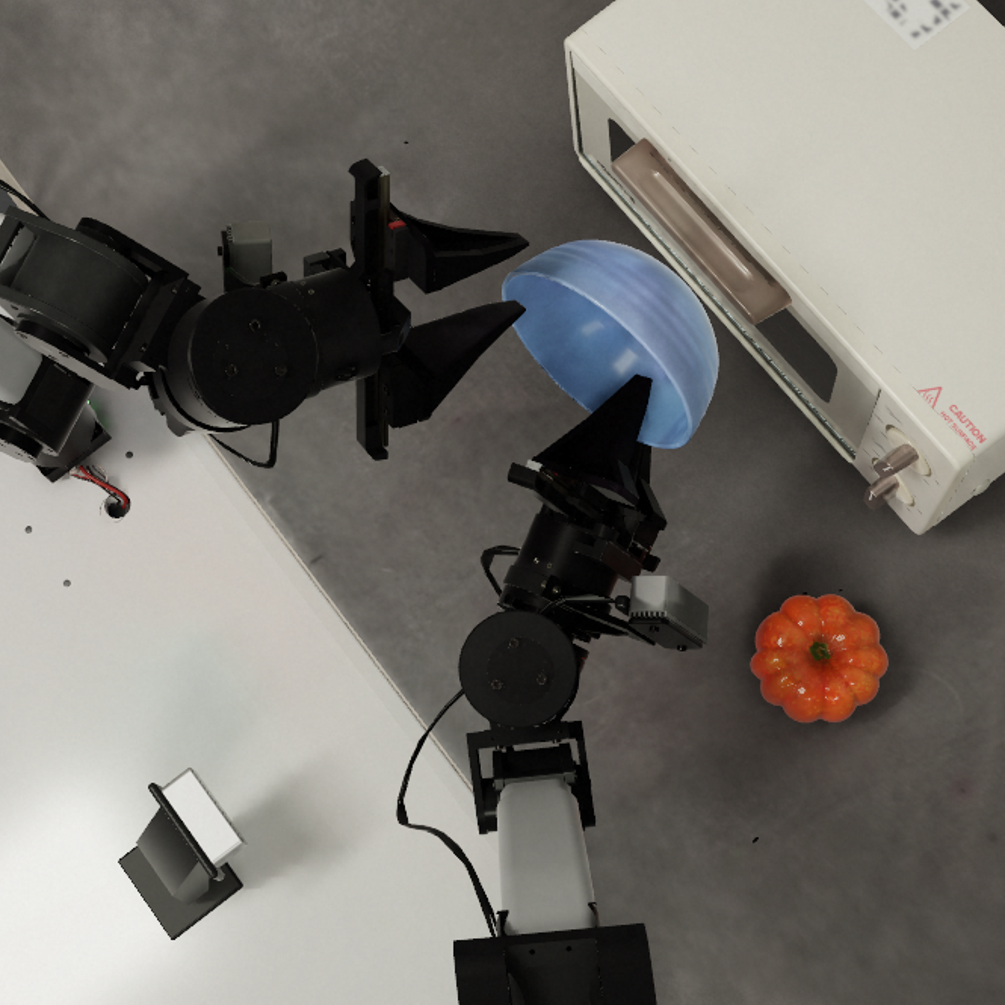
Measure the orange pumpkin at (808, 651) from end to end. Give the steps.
Actual span: about 8.2 cm
Opposite edges: (763, 619), (873, 698)
Apparent span = sqrt((873 - 763)^2 + (698 - 619)^2) = 135 px
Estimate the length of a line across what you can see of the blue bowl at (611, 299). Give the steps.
Actual span: about 12.2 cm
Opposite edges: (542, 254), (703, 415)
Apparent span = sqrt((703 - 542)^2 + (415 - 254)^2) = 228 px
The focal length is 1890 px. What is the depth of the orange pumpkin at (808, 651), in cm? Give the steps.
Distance = focal length * actual span / apparent span = 1890 * 8.2 / 135 = 114.8 cm
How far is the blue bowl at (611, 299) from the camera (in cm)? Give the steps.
Distance = focal length * actual span / apparent span = 1890 * 12.2 / 228 = 101.1 cm
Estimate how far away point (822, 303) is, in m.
1.10
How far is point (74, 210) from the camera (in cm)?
143.8
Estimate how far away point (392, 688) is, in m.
1.29
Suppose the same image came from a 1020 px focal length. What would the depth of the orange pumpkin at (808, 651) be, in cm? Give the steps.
Distance = focal length * actual span / apparent span = 1020 * 8.2 / 135 = 62.0 cm
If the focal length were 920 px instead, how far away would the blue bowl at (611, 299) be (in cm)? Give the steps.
Distance = focal length * actual span / apparent span = 920 * 12.2 / 228 = 49.2 cm
